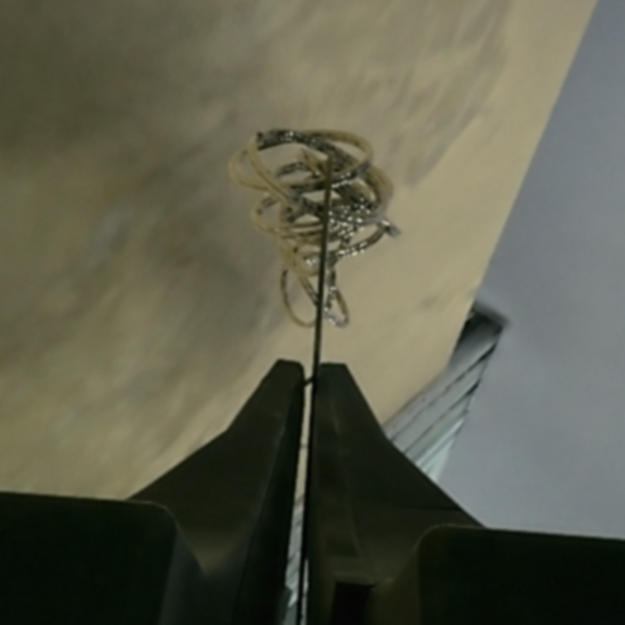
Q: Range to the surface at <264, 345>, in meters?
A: about 0.29 m
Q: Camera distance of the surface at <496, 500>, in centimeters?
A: about 59 cm
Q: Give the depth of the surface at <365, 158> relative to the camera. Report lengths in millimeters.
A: about 144 mm
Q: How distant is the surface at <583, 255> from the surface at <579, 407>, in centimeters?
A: about 9 cm
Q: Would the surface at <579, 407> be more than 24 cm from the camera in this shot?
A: yes
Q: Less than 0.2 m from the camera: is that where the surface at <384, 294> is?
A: no
